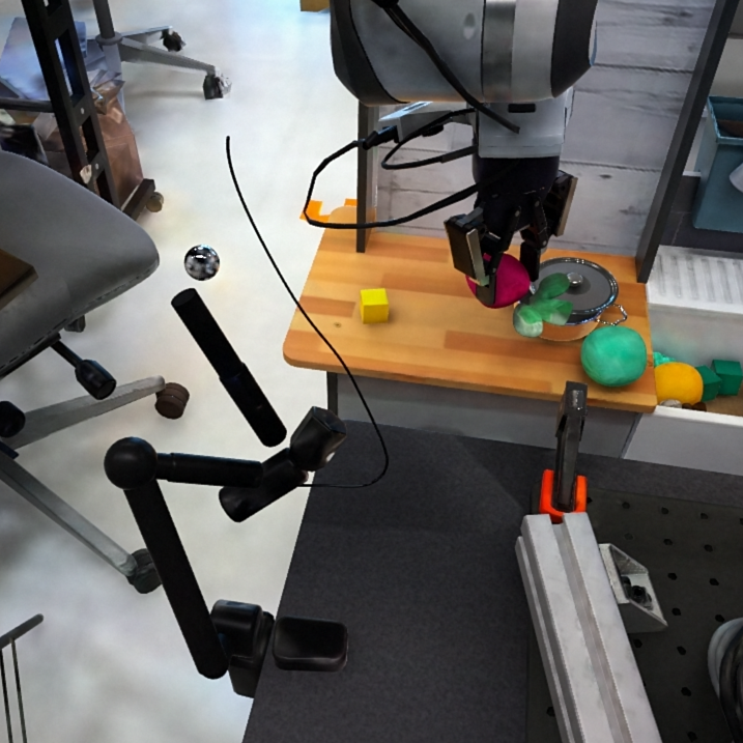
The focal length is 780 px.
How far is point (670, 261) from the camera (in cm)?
95.5
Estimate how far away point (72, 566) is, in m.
1.345
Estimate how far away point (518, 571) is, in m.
0.518
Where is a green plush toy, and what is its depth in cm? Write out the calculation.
Pixel: (612, 355)
Edges: (614, 325), (614, 386)
Size in pixels = 386 - 325 = 61 px
Real size ≈ 6.2 cm
Depth = focal length * real size / size in pixels = 780 * 6.2 / 61 = 79.3 cm
